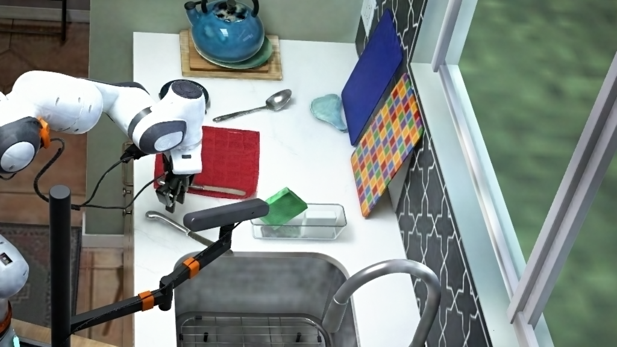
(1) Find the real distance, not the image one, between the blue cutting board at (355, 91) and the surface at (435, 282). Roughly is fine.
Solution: 1.0 meters
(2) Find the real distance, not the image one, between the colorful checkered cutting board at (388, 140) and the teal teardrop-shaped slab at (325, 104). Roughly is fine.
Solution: 0.4 meters
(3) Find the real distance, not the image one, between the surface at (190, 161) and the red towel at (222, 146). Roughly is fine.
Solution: 0.5 meters
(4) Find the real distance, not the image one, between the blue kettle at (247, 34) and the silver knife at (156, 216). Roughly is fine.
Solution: 0.7 meters
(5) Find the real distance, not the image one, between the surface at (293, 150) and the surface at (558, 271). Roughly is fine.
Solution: 1.1 meters
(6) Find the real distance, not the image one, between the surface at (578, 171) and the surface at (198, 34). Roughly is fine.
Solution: 1.5 meters
